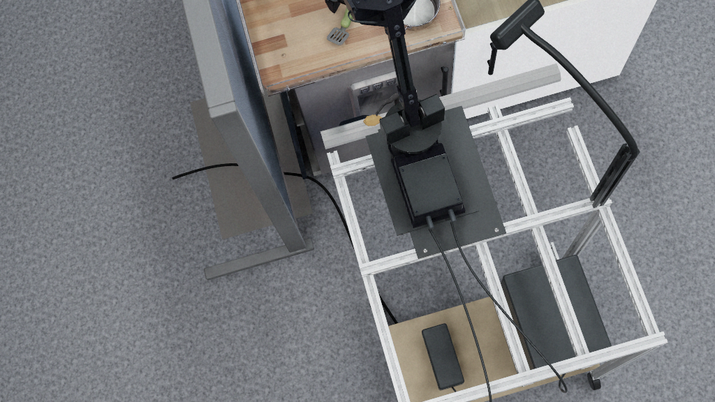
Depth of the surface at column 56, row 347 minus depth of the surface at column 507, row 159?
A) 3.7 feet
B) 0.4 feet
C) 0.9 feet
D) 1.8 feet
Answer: D)
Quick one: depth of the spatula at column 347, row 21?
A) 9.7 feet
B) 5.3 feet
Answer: B)
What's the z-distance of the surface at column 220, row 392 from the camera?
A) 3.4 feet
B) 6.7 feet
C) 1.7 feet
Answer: B)
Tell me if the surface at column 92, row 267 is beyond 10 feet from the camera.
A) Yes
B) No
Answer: B)
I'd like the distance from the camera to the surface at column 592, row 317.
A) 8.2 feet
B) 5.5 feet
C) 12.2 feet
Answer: B)
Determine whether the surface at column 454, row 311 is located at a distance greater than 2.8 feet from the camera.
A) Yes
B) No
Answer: A)
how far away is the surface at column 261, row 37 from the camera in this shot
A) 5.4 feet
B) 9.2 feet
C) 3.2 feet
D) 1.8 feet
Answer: A)
